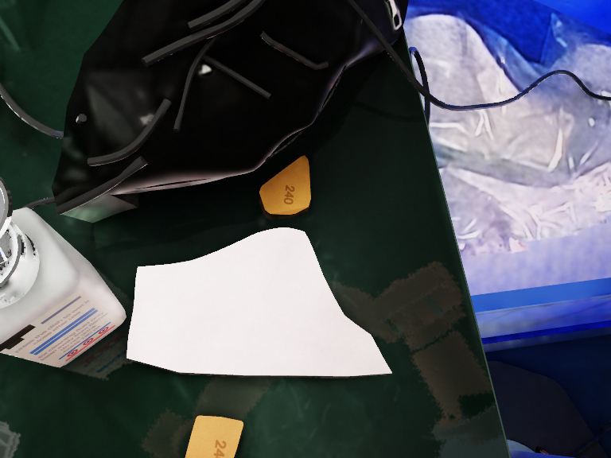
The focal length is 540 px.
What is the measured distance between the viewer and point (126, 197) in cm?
36.8

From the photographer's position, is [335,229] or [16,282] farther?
[335,229]

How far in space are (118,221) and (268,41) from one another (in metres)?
0.16

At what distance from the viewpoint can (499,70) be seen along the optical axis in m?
0.65

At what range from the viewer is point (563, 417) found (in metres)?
1.05

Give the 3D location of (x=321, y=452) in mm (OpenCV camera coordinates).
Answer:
(10, 139, 339)

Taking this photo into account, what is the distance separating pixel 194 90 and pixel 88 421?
0.22 m

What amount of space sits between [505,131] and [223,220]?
375 mm

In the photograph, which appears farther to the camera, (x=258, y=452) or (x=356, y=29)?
(x=356, y=29)

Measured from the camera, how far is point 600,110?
652 millimetres

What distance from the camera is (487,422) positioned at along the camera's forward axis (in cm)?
35.3

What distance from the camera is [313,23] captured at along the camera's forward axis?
14.02 inches

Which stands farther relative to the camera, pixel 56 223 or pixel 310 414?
pixel 56 223

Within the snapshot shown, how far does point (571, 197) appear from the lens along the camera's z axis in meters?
0.61

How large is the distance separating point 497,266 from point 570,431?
25.21 inches

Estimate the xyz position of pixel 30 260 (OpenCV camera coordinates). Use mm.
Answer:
(-124, 14, 245)

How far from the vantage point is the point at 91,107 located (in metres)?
0.32
